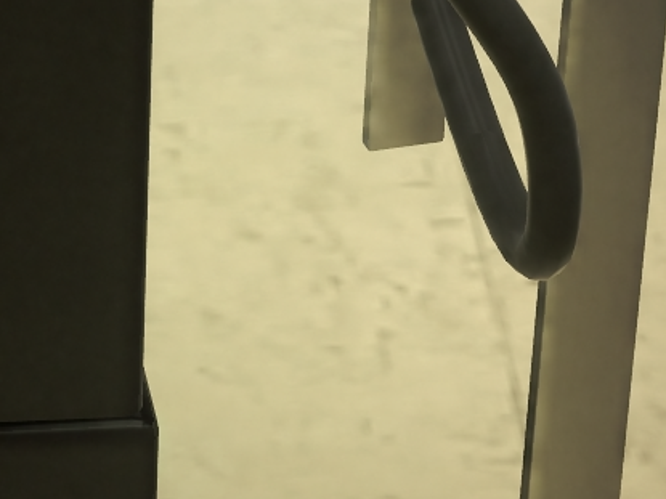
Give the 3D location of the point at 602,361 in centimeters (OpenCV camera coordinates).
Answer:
(5.0, 2.1, 87.8)

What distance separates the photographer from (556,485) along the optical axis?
2.919 ft

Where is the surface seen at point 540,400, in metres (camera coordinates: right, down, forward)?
(0.039, 0.028, 0.878)

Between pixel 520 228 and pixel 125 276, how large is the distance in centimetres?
38.3

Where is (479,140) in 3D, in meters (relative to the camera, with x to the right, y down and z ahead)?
(0.017, -0.013, 0.556)

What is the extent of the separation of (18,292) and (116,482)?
47mm

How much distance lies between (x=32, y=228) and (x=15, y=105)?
0.027m

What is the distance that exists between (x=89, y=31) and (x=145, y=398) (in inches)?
3.46

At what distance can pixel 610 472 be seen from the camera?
2.926 ft

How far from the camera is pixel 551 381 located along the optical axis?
34.51 inches

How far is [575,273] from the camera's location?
86.5cm

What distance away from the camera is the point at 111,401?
0.922 metres

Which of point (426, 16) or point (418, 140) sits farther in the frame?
point (418, 140)

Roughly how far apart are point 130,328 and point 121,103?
0.050 m

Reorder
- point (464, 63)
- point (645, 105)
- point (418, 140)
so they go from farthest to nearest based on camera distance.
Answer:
point (418, 140) → point (645, 105) → point (464, 63)

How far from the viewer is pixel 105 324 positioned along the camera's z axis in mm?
913

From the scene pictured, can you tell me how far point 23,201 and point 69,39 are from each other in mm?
36

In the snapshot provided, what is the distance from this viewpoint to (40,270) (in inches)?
35.62

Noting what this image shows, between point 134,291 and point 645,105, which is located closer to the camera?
point 645,105

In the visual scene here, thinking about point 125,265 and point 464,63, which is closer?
point 464,63

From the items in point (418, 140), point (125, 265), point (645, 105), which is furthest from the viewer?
point (418, 140)

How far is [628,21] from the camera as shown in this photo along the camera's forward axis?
840 millimetres

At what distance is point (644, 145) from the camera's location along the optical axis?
0.855 meters
